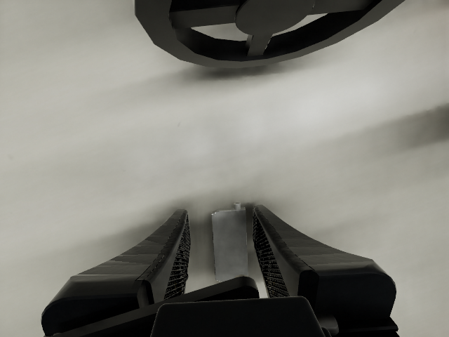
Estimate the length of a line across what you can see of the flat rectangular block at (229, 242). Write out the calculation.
Real span ≈ 2.1 cm
Opposite edges: (213, 243), (246, 241)
Apparent span = √((246 - 213)² + (243 - 241)²) = 33 px
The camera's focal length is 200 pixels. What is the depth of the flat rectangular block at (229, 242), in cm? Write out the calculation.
Depth = focal length × real span / apparent span = 200 × 2.1 / 33 = 12.7 cm
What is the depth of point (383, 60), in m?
0.119
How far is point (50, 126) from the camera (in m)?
0.118
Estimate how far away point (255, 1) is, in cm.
5.5
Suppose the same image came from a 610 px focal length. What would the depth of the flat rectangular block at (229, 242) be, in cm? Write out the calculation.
Depth = focal length × real span / apparent span = 610 × 2.1 / 33 = 38.8 cm
